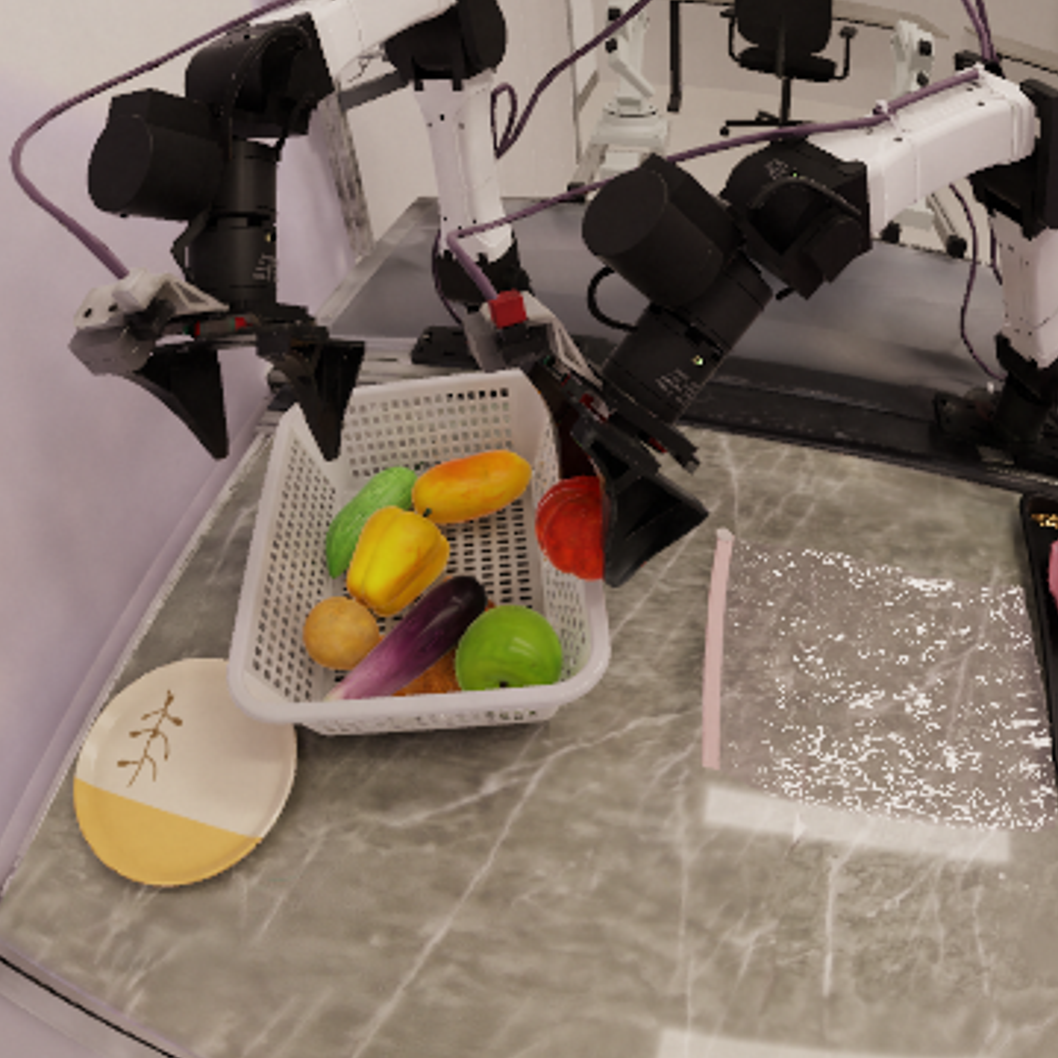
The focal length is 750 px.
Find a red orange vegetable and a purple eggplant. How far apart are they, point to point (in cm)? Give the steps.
Red orange vegetable: pixel (577, 545), depth ≈ 46.2 cm
Purple eggplant: pixel (409, 639), depth ≈ 55.3 cm
Gap across the image ≈ 12.7 cm
Depth gap = 55.3 - 46.2 = 9.1 cm
Straight-line distance = √(gap across the image² + depth gap²) = √(12.7² + 9.1²) = 15.6 cm
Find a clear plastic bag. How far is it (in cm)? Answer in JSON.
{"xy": [789, 662], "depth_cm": 56.6}
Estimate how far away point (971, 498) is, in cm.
64.8
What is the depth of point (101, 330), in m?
0.341
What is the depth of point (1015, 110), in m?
0.314
